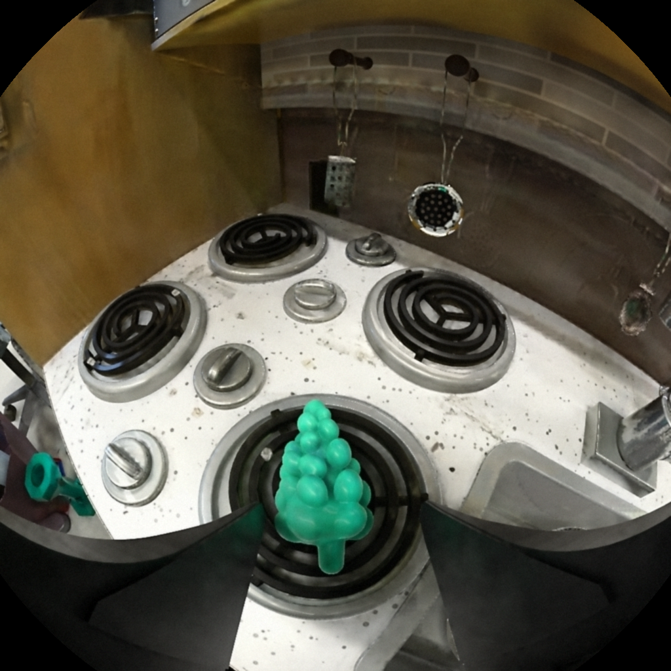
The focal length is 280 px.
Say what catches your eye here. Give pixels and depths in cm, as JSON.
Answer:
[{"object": "hob knob", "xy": [238, 369], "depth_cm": 17.9}, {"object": "hanging utensil", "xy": [427, 230], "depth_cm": 21.8}, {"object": "green dumbbell-shaped stand", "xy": [44, 465], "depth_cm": 38.4}]

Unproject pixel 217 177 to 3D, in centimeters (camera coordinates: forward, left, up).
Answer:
(27.6, 13.7, 18.3)

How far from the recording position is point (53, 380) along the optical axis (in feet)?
0.564

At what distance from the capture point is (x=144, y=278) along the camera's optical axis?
0.854 ft

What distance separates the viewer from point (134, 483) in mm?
122

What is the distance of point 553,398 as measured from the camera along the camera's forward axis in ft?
0.576

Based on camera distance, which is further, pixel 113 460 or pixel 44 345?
pixel 44 345

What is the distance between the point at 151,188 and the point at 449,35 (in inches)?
11.99

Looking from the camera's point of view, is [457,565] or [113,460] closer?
[457,565]

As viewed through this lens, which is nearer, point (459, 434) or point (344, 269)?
point (459, 434)

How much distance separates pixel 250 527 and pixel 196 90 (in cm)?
35.2

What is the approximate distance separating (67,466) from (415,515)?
43.06 inches

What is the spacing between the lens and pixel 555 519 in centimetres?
14.3

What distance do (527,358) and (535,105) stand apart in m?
0.208

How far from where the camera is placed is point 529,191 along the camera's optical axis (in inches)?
7.51

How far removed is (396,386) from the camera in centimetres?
18.6

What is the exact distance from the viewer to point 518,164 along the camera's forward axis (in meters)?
0.181

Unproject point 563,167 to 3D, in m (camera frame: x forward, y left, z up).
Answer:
(0.155, -0.194, 0.143)
